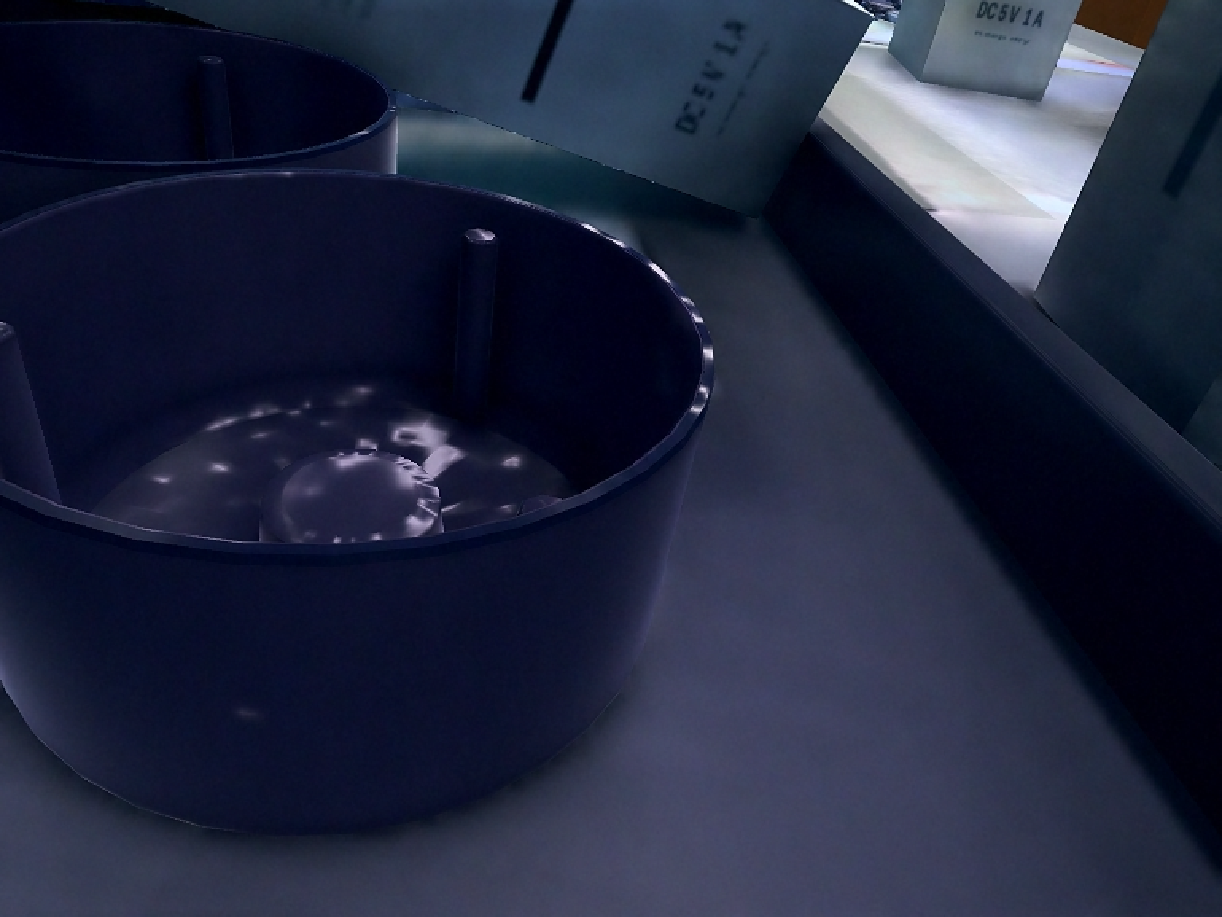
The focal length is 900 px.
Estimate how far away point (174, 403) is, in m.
0.145
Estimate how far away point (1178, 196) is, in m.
0.173
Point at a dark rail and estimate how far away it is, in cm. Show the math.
Pixel: (1025, 429)
Edge pixels: (977, 507), (1131, 393)
Size in the image = √((1131 − 977)² + (507 − 393)²) = 192 px
True size ≈ 3.4 cm
Distance from the camera = focal length × true size / size in the image = 900 × 3.4 / 192 = 15.9 cm
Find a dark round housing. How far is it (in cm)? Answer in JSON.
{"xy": [424, 478], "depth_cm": 13.0}
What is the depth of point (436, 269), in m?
0.150
